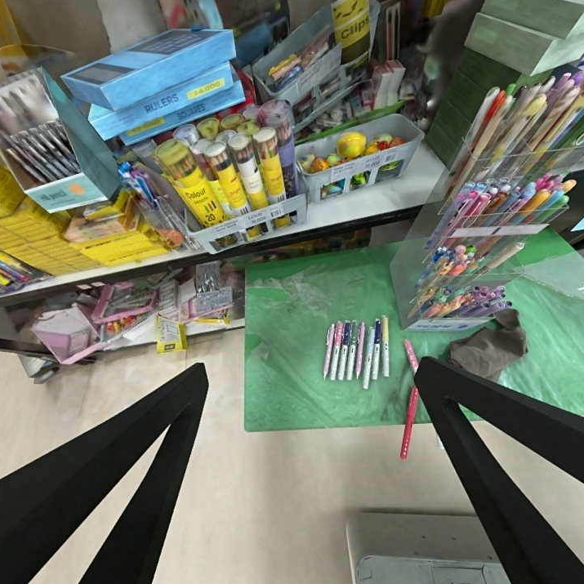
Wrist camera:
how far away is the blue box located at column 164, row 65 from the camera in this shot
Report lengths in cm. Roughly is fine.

approximately 28cm

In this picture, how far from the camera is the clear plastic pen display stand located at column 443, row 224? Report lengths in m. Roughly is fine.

approximately 0.33m

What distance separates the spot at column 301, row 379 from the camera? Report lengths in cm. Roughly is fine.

approximately 46cm

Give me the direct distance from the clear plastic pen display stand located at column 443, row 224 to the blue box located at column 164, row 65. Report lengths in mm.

approximately 477mm

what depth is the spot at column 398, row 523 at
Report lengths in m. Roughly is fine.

approximately 0.60m

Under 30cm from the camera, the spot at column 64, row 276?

no

